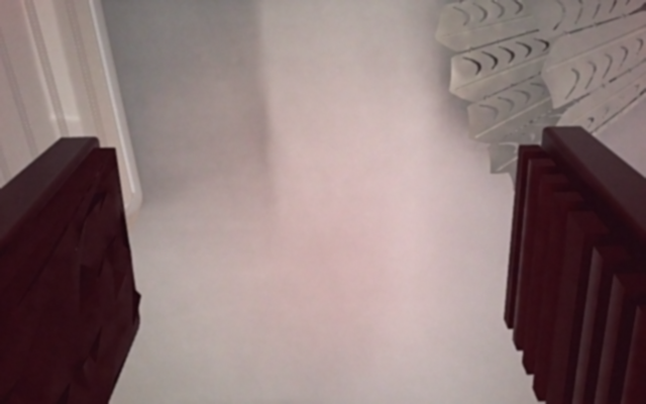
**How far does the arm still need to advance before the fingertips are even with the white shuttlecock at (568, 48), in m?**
0.061 m

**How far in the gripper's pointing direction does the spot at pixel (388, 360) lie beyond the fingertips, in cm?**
14.1 cm

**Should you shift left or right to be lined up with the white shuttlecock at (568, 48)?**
right

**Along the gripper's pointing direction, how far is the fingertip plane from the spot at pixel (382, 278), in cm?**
13.4 cm

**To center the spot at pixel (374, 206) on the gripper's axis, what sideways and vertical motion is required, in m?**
right by 0.016 m, then down by 0.054 m

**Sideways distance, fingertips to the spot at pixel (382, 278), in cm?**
right by 1.9 cm

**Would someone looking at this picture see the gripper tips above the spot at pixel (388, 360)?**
yes

